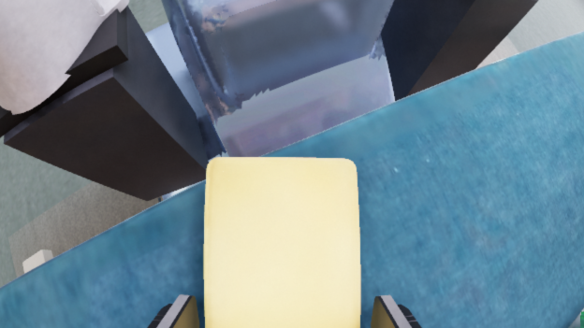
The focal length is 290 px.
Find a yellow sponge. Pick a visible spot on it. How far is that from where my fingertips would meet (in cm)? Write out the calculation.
Where the fingertips would meet: at (285, 309), depth ≈ 13.3 cm
Yellow sponge: at (286, 249), depth ≈ 12.7 cm
Ahead = object depth - fingertip depth = 12.7 - 13.3 = -0.6 cm
Right of the fingertips ≈ 0.1 cm
Down from the fingertips ≈ -3.2 cm
Total distance = √(ahead² + right² + down²) = √((-0.6)² + 0.1² + (-3.2)²) = 3.3 cm
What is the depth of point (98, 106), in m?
0.210
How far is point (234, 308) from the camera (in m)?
0.121
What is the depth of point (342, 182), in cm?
13.3
